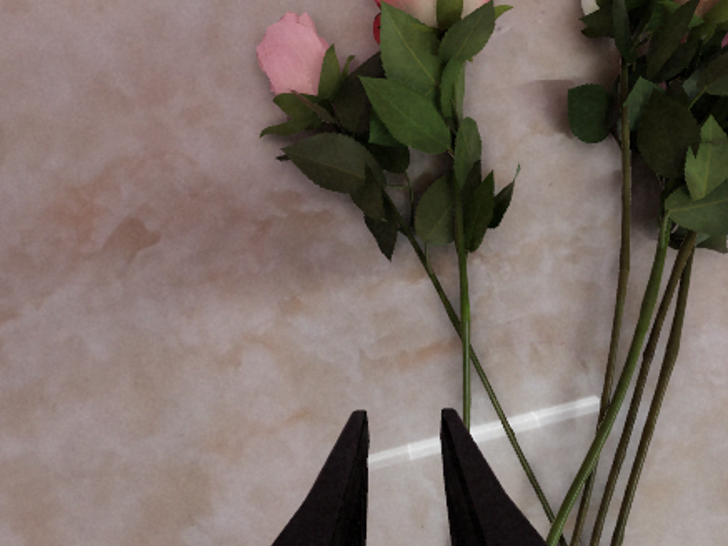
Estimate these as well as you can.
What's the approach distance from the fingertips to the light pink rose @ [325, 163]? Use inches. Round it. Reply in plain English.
In the pointing direction, the distance still to close between the jaws and the light pink rose @ [325, 163] is 4 inches.
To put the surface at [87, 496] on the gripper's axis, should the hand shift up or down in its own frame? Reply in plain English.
In the gripper's frame, the vertical direction toward the surface at [87, 496] is down.
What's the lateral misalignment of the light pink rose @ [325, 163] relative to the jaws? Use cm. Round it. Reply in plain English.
The left/right displacement of the light pink rose @ [325, 163] relative to the tool tip is 4 centimeters left.
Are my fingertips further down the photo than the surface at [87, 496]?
No.
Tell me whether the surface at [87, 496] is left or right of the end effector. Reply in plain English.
To bring the tool in line with the surface at [87, 496], nudge it left.
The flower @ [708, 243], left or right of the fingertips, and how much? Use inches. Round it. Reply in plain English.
Taken left-right from the claw, the flower @ [708, 243] is located 8 inches right.
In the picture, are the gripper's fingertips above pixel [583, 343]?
No.
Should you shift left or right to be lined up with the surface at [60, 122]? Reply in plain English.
The surface at [60, 122] lies to the gripper's left.
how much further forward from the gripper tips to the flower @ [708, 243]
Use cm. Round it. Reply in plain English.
The flower @ [708, 243] lies ahead of the gripper tips, along the gripper axis, by 10 centimeters.
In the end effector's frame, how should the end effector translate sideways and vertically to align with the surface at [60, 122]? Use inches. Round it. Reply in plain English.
To center the surface at [60, 122] on the tool axis, the gripper moves 10 inches left and 4 inches up.
